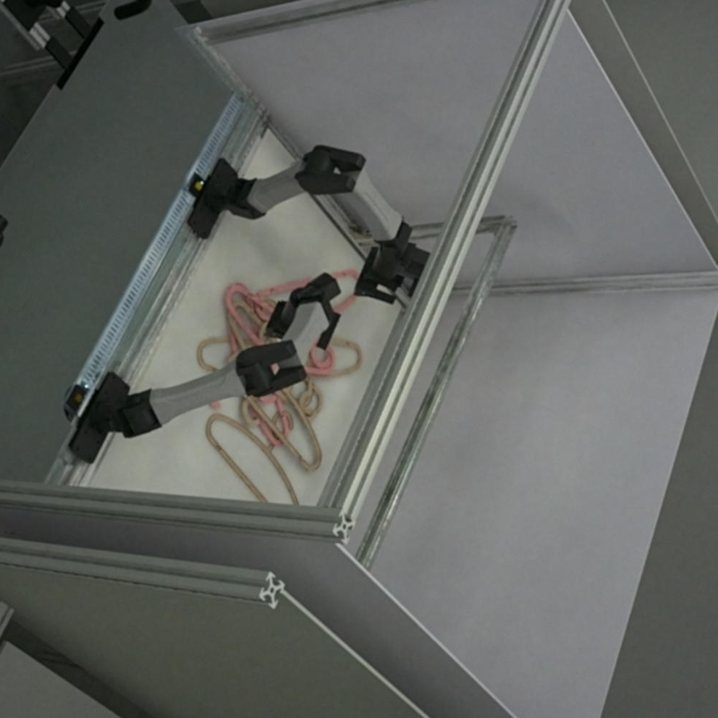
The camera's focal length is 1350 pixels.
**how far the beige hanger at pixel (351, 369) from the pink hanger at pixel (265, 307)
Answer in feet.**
1.3

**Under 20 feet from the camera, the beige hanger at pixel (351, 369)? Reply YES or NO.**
YES

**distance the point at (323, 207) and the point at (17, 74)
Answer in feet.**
2.9

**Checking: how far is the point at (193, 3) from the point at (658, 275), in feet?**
5.8

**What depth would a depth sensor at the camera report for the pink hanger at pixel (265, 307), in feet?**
10.9

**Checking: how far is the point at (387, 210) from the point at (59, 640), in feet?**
3.8

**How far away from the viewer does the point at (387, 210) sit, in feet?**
9.8

